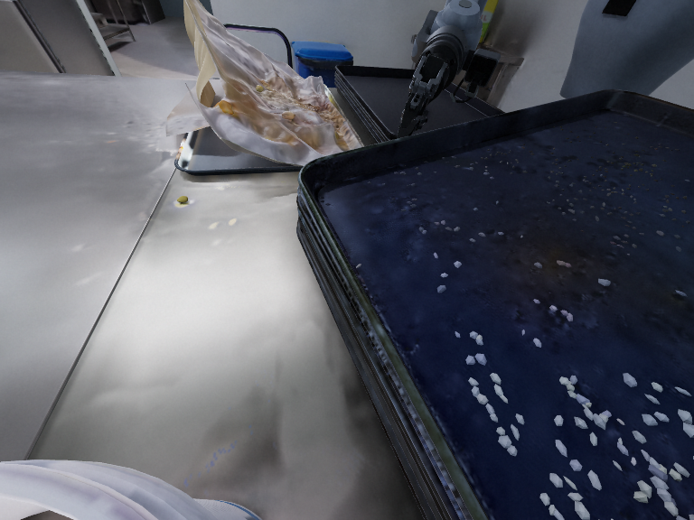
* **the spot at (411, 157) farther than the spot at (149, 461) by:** 14.4 centimetres.
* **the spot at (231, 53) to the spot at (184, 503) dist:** 83.2 centimetres.
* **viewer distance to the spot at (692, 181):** 29.6 centimetres.
